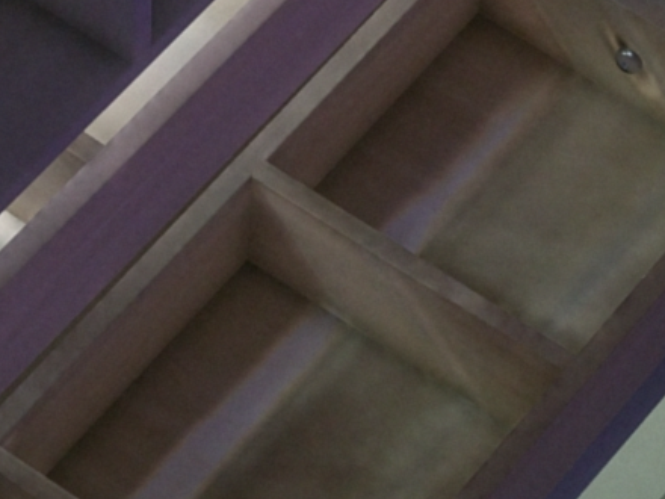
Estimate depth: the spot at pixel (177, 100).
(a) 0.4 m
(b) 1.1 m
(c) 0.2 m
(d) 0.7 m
b
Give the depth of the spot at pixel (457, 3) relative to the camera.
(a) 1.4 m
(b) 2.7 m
a
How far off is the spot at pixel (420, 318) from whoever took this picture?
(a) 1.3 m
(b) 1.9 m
a
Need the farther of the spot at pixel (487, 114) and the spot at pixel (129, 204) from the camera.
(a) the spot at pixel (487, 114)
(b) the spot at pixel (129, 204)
a
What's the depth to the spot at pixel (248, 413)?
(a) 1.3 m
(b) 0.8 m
a
